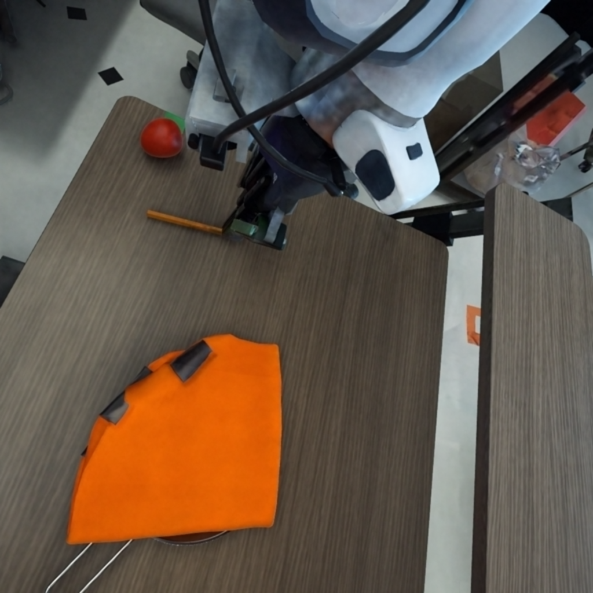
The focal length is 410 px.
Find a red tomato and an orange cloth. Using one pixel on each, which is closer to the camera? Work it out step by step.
Red tomato: pixel (158, 141), depth ≈ 40.8 cm
Orange cloth: pixel (190, 429), depth ≈ 32.3 cm
Compare the depths: 32.3 < 40.8
Answer: orange cloth
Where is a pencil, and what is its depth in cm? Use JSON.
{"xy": [178, 219], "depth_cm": 41.8}
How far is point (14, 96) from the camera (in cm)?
108.7
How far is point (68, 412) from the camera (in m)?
0.336
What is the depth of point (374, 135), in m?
0.255
